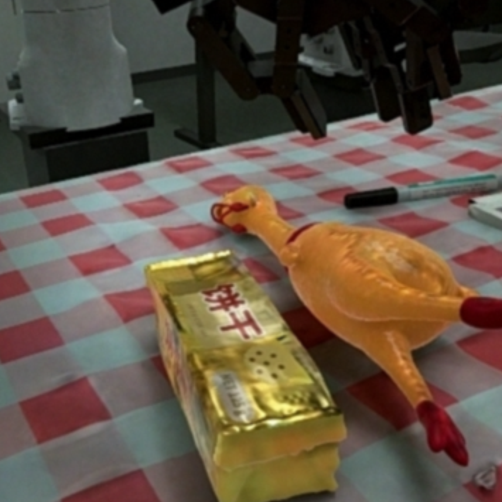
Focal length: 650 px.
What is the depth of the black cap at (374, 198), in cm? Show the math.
Real span ~ 4.5 cm
Endpoints: (343, 203), (397, 195)
Apparent span = sqrt((397 - 343)**2 + (203 - 195)**2) = 55 px
Depth = focal length * real span / apparent span = 650 * 4.5 / 55 = 53.2 cm
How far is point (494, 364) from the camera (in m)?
0.361
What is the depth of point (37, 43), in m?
0.795
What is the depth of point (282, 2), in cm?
29.9
